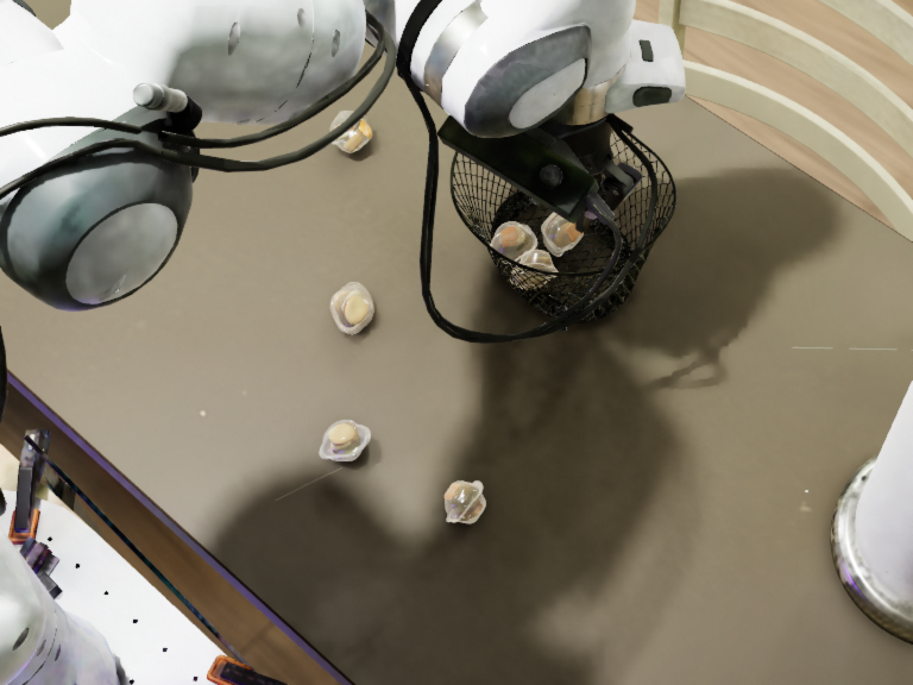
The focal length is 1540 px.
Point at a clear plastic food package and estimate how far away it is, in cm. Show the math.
Pixel: (348, 307)
Edge pixels: (338, 291), (365, 325)
Size in the image = sqrt((365 - 338)**2 + (325 - 291)**2) = 43 px
True size ~ 3.9 cm
Distance = focal length * true size / size in the image = 1540 * 3.9 / 43 = 139.7 cm
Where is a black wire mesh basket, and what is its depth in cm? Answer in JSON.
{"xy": [499, 257], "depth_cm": 133.2}
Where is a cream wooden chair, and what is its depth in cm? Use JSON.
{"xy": [831, 69], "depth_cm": 164.7}
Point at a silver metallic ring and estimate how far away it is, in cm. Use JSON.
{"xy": [843, 539], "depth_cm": 125.7}
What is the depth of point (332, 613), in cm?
126.5
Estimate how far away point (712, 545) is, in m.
1.283
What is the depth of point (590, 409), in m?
1.350
